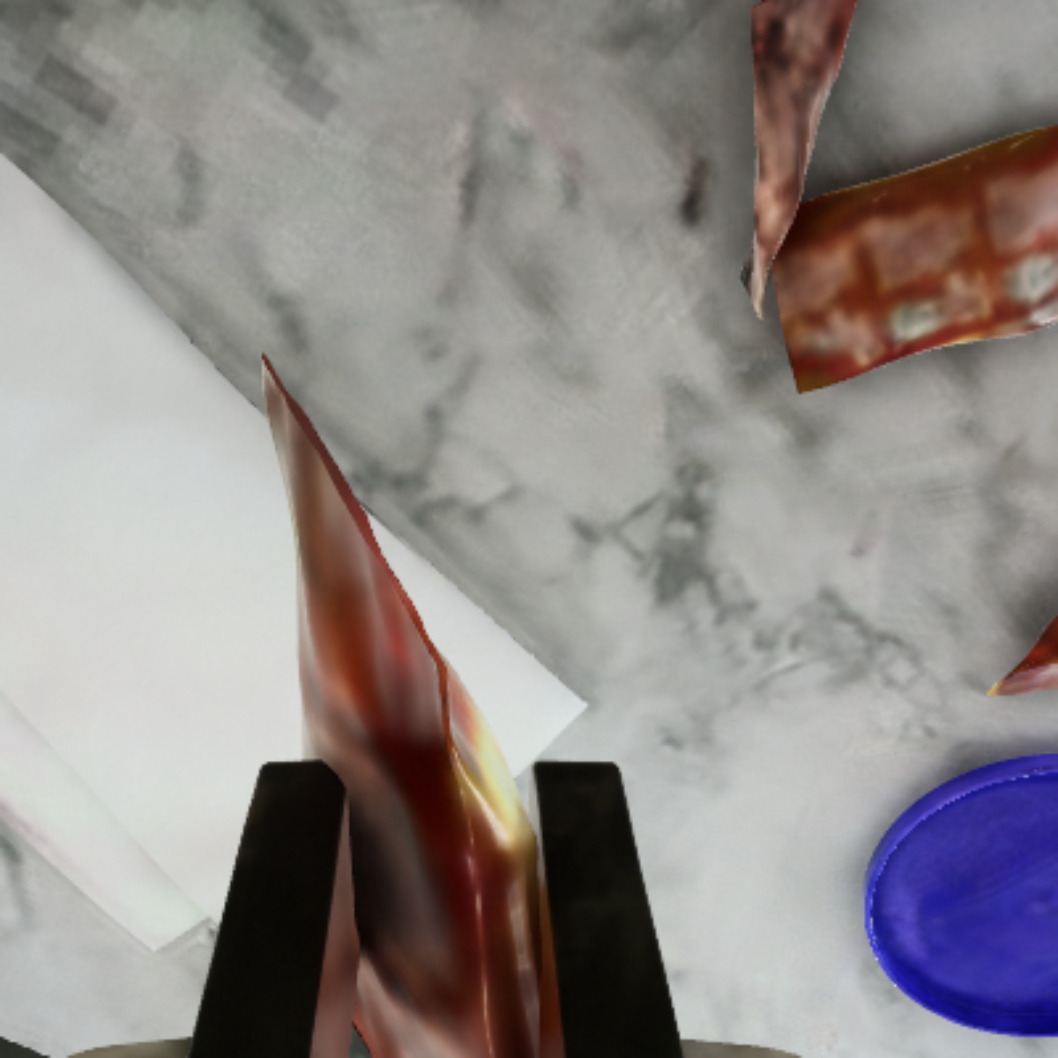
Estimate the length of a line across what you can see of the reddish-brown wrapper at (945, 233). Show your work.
True span ≈ 3.6 cm
Edges: (927, 164), (975, 341)
Span in the image = √((975 - 927)² + (341 - 164)²) = 183 px
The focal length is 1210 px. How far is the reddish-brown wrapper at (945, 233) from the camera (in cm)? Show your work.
Depth = focal length · true span / span in the image = 1210 · 3.6 / 183 = 23.8 cm
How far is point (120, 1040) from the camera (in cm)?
38.4
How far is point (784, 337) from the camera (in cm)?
24.5
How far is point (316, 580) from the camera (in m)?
0.091
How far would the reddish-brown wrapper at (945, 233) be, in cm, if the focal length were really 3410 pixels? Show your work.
Depth = focal length · true span / span in the image = 3410 · 3.6 / 183 = 67.1 cm
